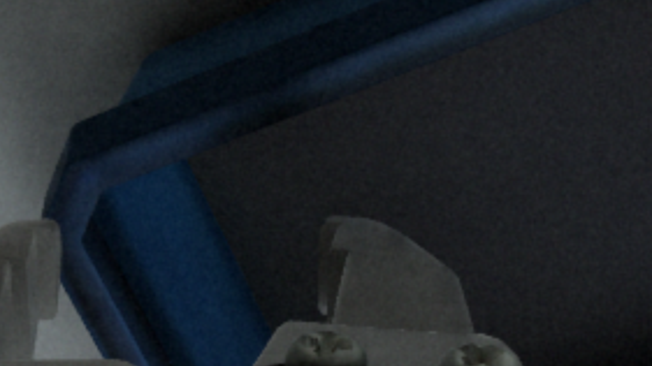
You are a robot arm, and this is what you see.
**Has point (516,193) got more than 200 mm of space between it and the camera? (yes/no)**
yes

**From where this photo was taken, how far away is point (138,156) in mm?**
183 mm

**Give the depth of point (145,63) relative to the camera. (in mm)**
230 mm

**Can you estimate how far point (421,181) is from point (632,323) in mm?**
48 mm

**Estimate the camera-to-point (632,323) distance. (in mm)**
264 mm

